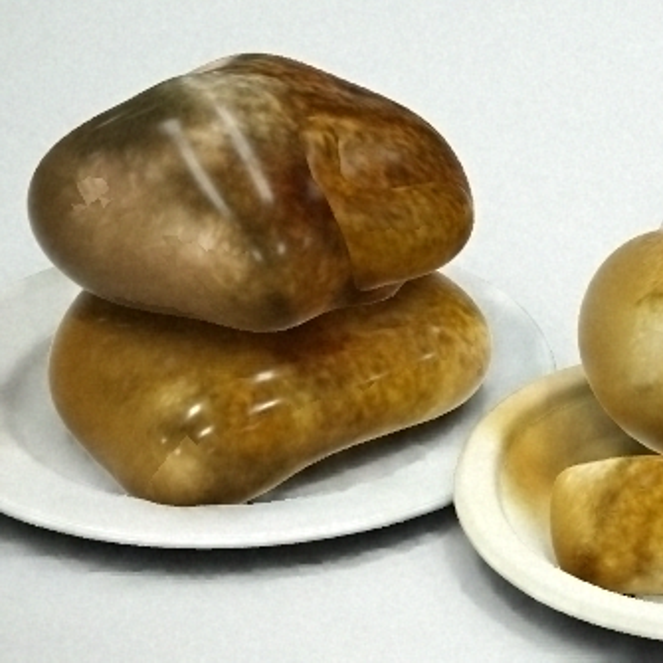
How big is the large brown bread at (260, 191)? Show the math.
True span ≈ 11.8 cm
Opposite edges: (45, 255), (443, 137)
Apparent span = √((443 − 45)² + (255 − 137)²) = 415 px
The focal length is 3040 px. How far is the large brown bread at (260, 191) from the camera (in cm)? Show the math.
Depth = focal length × true span / apparent span = 3040 × 11.8 / 415 = 86.4 cm
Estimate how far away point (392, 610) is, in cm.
79.7
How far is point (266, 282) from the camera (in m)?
0.822
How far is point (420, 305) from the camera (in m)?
0.874
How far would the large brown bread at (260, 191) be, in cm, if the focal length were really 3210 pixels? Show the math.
Depth = focal length × true span / apparent span = 3210 × 11.8 / 415 = 91.3 cm
